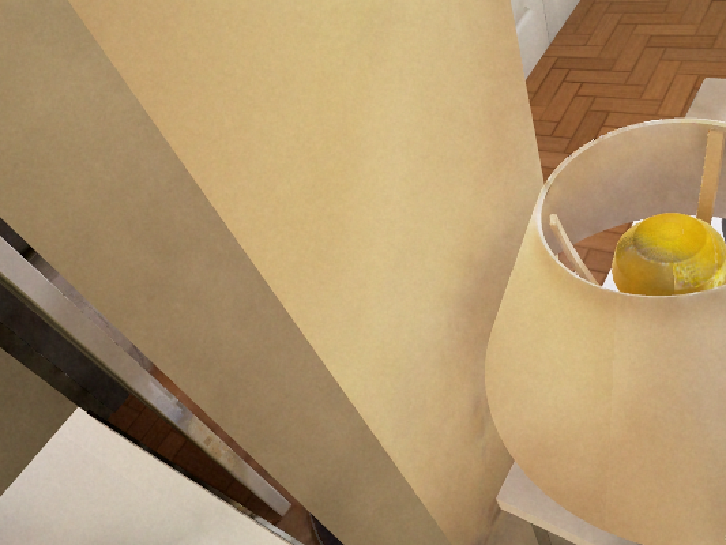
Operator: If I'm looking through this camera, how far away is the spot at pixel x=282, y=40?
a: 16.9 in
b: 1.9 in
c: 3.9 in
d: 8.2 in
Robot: d
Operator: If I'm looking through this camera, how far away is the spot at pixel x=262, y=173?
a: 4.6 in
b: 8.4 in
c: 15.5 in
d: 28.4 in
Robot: b
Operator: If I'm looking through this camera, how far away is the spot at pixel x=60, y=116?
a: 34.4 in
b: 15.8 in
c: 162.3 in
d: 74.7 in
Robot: b
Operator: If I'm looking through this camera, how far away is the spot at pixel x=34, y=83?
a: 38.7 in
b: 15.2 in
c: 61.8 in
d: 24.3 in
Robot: b
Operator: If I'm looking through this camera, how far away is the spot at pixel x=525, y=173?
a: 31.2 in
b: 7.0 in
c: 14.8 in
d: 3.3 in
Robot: c
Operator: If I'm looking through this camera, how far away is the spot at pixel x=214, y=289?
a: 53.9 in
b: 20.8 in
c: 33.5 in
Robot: b
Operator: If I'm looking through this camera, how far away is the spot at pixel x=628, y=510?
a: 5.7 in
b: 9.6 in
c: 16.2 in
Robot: b
